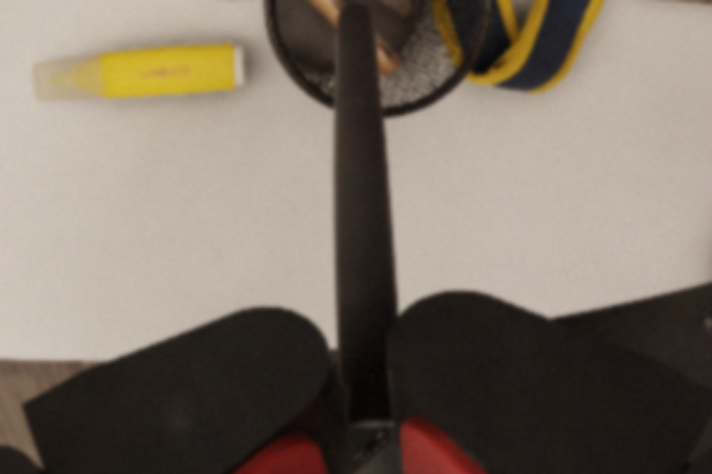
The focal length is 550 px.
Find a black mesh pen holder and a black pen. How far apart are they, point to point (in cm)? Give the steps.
Black mesh pen holder: pixel (394, 28), depth ~ 30.1 cm
Black pen: pixel (361, 271), depth ~ 11.9 cm
Offset in the image plane ~ 9.7 cm
Depth offset = 30.1 - 11.9 = 18.2 cm
Total distance = sqrt(offset in the image plane**2 + depth offset**2) = sqrt(9.7**2 + 18.2**2) = 20.6 cm
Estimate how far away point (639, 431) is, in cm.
7.0
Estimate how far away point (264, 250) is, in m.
0.33
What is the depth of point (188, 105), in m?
0.29
